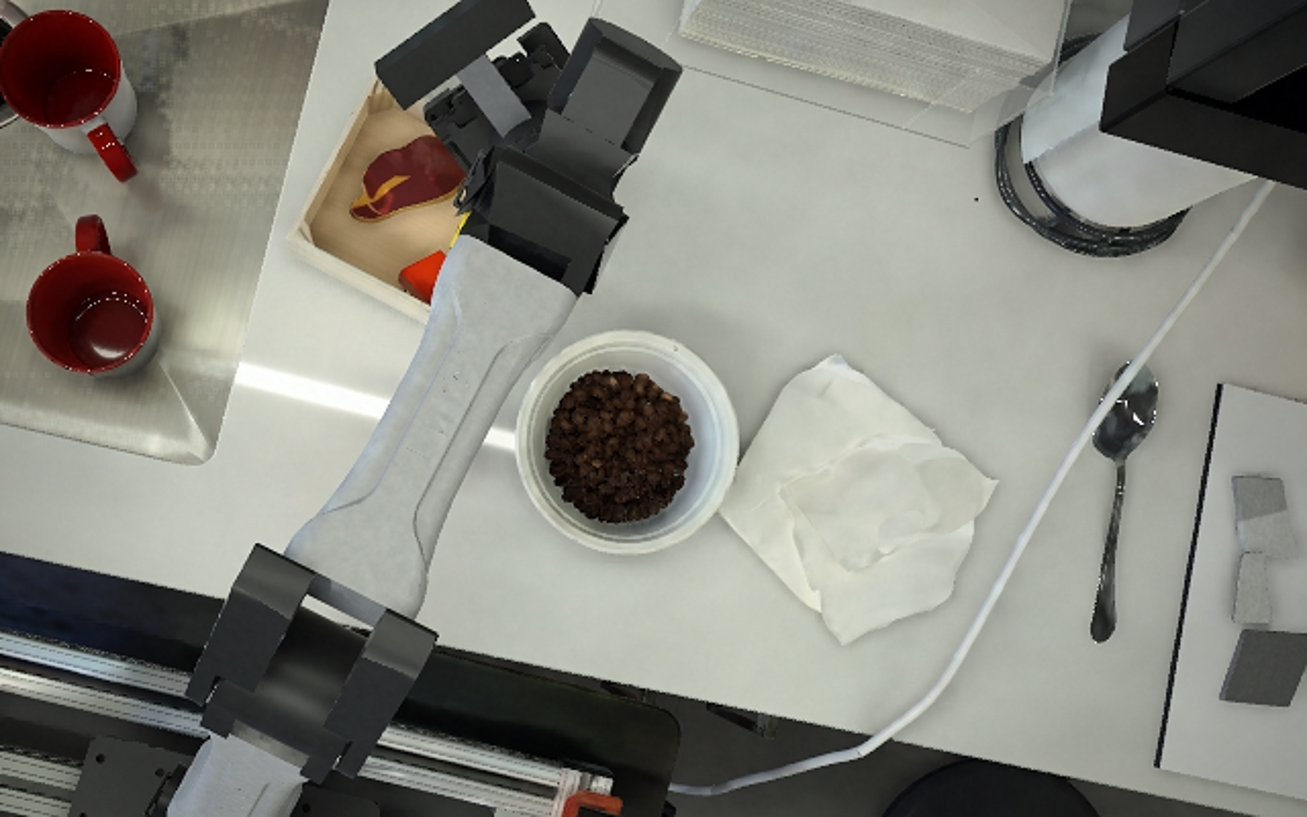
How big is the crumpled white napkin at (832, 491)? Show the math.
Real size ≈ 18.8 cm
Edges: (757, 431), (953, 589)
Size in pixels = sqrt((953 - 757)^2 + (589 - 431)^2) = 252 px
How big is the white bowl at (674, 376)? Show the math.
Real size ≈ 15.5 cm
Edges: (626, 329), (626, 553)
Size in pixels = 553 - 329 = 224 px
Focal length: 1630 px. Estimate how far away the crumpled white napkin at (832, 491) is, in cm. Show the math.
Depth = focal length * real size / size in pixels = 1630 * 18.8 / 252 = 121.6 cm
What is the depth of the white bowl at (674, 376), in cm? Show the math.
Depth = focal length * real size / size in pixels = 1630 * 15.5 / 224 = 112.8 cm
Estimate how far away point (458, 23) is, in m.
0.89
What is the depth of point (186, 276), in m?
1.30
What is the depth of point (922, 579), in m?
1.21
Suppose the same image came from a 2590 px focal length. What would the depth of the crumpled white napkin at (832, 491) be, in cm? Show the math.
Depth = focal length * real size / size in pixels = 2590 * 18.8 / 252 = 193.2 cm
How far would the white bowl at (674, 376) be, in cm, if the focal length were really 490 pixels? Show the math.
Depth = focal length * real size / size in pixels = 490 * 15.5 / 224 = 33.9 cm
